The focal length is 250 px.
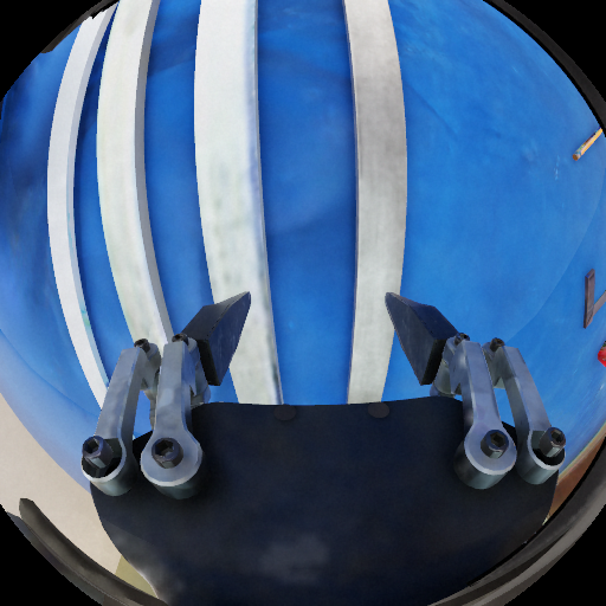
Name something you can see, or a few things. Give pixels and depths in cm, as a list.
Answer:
- long metal strip (129, 225): 17.3 cm
- long grey metal bar (378, 100): 13.4 cm
- try square (586, 311): 20.4 cm
- white metal strip (64, 155): 13.3 cm

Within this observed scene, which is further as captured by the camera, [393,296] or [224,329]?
[393,296]

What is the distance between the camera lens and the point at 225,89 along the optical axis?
0.13 m

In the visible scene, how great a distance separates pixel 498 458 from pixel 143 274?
24.5 cm

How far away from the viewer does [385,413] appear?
0.05 metres

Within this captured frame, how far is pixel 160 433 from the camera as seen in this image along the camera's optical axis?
33 mm

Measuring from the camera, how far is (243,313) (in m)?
0.12

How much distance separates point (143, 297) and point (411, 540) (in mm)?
247

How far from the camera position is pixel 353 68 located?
123 millimetres

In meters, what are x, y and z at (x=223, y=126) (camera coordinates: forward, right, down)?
(0.143, -0.058, -0.128)

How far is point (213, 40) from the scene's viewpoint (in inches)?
4.26

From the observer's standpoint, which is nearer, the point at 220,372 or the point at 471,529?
the point at 471,529

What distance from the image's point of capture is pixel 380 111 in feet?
0.45

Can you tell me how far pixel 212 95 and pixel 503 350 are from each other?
221 mm

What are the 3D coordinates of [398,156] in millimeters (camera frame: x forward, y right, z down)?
(152, 70, -107)

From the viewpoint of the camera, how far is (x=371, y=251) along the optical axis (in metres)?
0.18

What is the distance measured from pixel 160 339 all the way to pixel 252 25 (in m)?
0.29

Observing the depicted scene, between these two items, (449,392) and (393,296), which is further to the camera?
(393,296)
